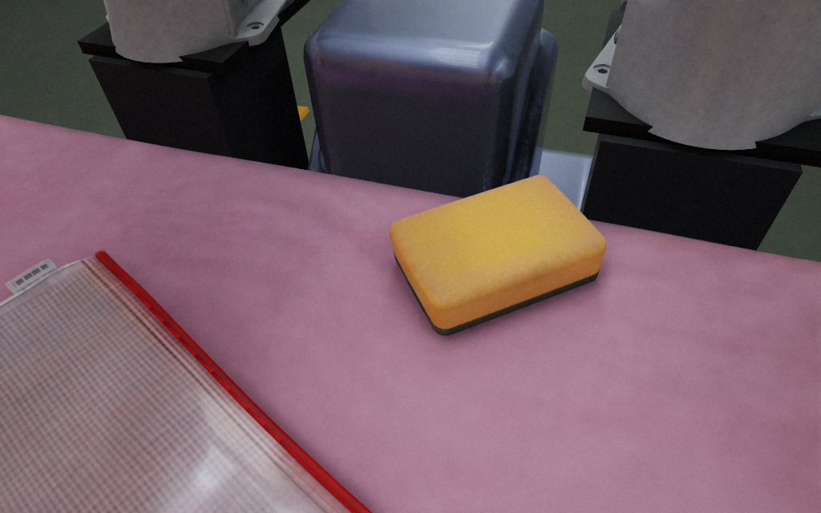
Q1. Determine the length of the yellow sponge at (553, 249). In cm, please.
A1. roughly 11.0 cm

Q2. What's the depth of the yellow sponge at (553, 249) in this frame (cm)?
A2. roughly 30.7 cm

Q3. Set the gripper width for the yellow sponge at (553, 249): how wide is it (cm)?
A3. roughly 7.6 cm

